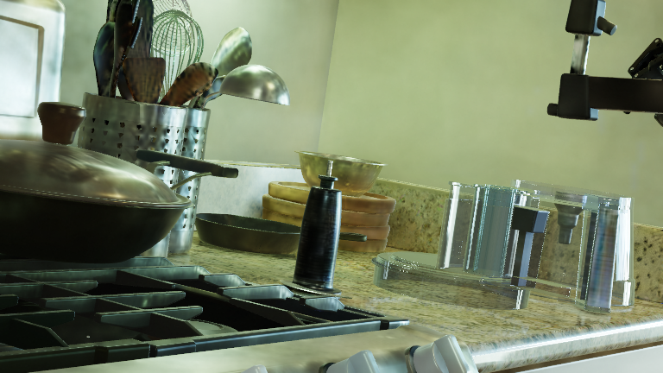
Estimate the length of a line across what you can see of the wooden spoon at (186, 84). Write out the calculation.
Real span ~ 3.2 cm
Edge pixels: (177, 76), (197, 95)
Span in pixels = sqrt((197 - 177)**2 + (95 - 76)**2) = 28 px
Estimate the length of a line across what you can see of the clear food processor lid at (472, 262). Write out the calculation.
Real span ~ 12.0 cm
Edge pixels: (468, 307), (478, 203)
Span in pixels = sqrt((478 - 468)**2 + (307 - 203)**2) = 104 px
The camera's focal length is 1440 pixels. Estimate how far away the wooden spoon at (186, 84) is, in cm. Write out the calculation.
Depth = focal length * real span / span in pixels = 1440 * 3.2 / 28 = 164.6 cm
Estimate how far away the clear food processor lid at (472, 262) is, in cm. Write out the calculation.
Depth = focal length * real span / span in pixels = 1440 * 12.0 / 104 = 166.2 cm
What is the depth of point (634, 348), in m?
1.838
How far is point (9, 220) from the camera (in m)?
1.261
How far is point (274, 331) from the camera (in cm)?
117.1
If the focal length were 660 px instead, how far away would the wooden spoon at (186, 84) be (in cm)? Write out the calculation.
Depth = focal length * real span / span in pixels = 660 * 3.2 / 28 = 75.4 cm
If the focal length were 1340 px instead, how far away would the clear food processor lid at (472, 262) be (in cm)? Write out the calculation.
Depth = focal length * real span / span in pixels = 1340 * 12.0 / 104 = 154.6 cm
